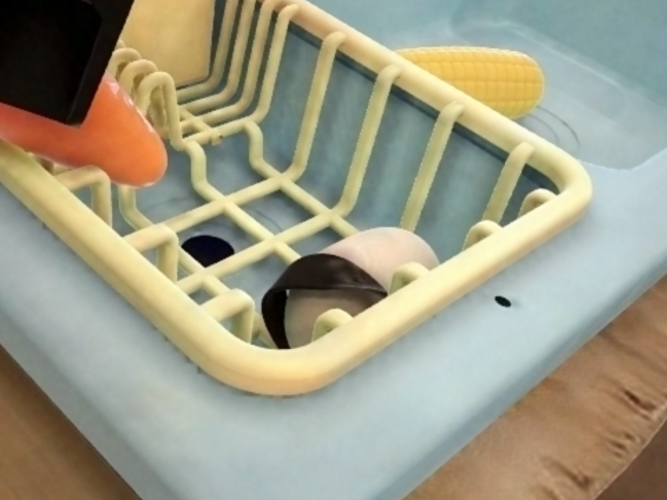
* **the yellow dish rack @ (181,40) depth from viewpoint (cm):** 30.3
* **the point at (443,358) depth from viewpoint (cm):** 17.9
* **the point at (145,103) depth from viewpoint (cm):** 25.9
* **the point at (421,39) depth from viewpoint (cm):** 44.2
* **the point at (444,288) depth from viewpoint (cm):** 18.6
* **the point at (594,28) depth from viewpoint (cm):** 45.0
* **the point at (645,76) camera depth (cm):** 44.0
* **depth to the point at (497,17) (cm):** 47.9
